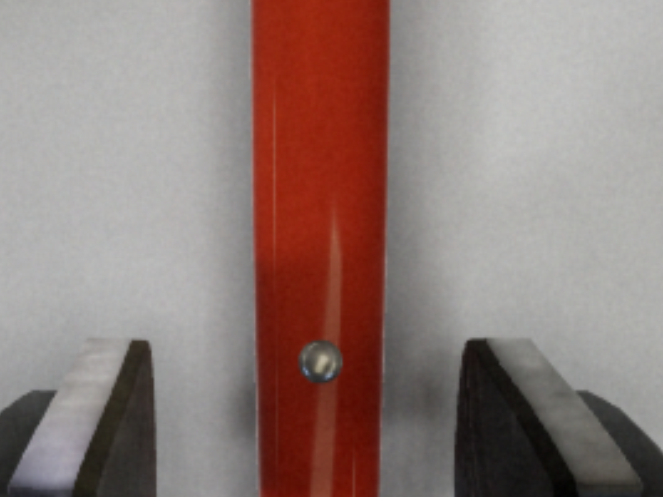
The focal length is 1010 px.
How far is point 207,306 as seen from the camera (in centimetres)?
12.5

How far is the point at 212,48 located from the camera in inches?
5.16

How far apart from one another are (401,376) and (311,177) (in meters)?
0.028

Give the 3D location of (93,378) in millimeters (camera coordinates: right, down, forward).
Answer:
(-22, 12, 91)

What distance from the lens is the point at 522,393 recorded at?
0.298 feet

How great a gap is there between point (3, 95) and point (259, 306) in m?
0.045

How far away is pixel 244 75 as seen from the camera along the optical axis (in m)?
0.131

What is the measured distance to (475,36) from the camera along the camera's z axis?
133 millimetres

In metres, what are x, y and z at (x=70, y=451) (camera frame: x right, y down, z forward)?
(-0.020, 0.016, 0.076)

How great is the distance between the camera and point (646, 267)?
12.9 cm

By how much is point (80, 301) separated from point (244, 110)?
0.032 metres

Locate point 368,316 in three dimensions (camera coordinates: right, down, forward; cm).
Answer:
(0.4, 0.8, 11.4)

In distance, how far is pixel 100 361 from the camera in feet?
0.312

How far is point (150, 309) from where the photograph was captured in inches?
4.90

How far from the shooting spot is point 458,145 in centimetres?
13.1

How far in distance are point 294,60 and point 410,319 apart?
0.113 feet

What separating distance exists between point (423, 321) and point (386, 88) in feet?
0.095
